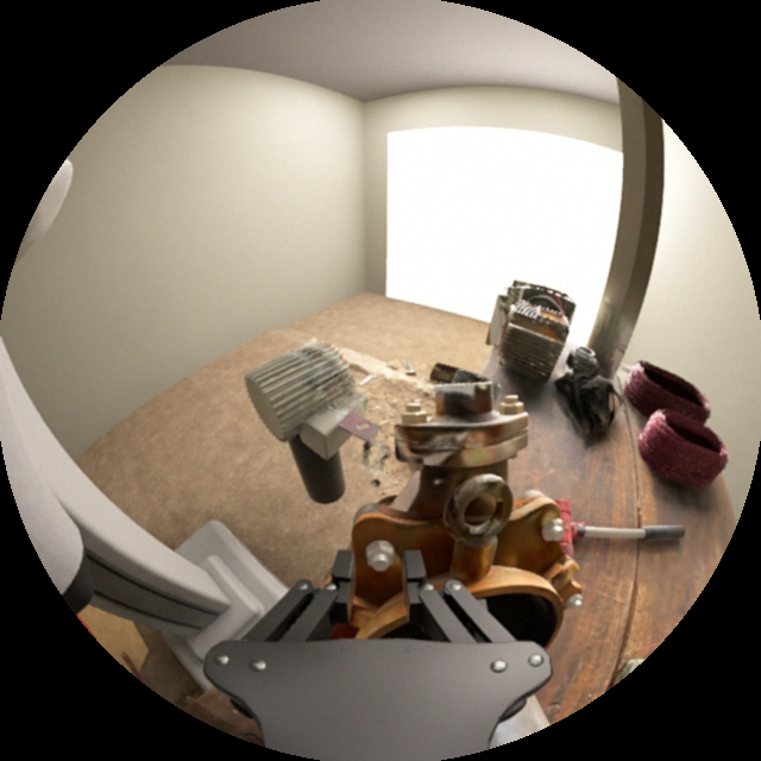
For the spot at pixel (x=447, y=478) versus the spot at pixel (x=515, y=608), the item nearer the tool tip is the spot at pixel (x=447, y=478).
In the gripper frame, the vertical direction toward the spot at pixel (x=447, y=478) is up.
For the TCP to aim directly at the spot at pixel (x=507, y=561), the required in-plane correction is 0.072 m right and 0.019 m down.
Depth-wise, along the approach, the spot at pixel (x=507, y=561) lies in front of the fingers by 0.014 m.
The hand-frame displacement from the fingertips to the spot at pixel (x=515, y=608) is 0.087 m right, 0.061 m down and 0.009 m forward.
